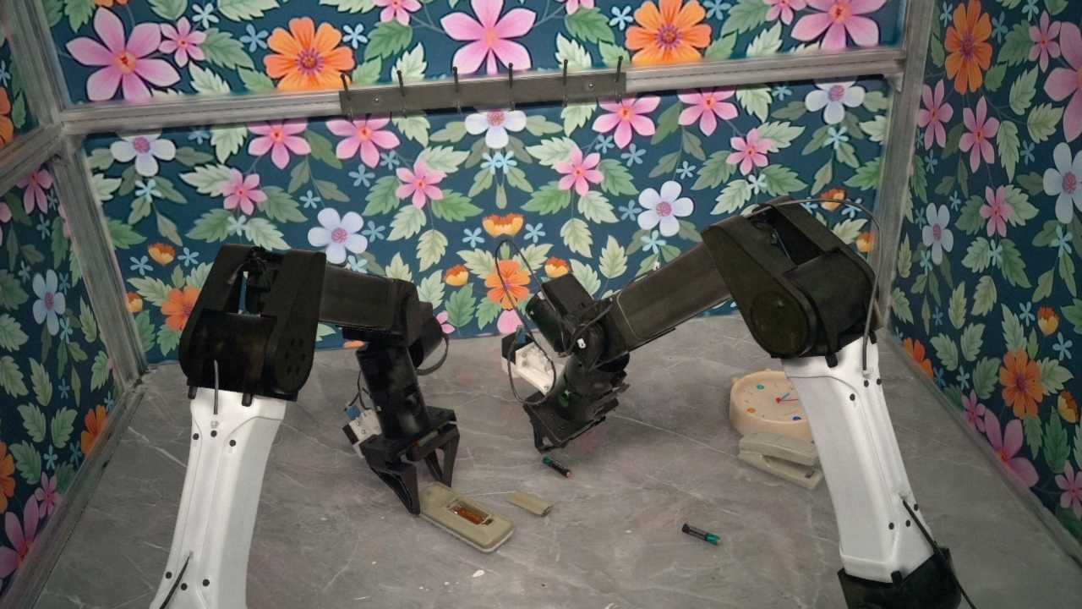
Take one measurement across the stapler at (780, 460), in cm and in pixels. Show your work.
Actual size ≈ 5.1 cm
Edge pixels: (775, 474), (790, 436)
Apparent size = sqrt((790 - 775)^2 + (474 - 436)^2) = 41 px
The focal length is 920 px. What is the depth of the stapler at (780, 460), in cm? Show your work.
Depth = focal length * actual size / apparent size = 920 * 5.1 / 41 = 114.4 cm
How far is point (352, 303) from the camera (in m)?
0.901
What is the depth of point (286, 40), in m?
1.258
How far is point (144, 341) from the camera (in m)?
1.455
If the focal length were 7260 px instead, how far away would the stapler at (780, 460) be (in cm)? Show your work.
Depth = focal length * actual size / apparent size = 7260 * 5.1 / 41 = 903.1 cm
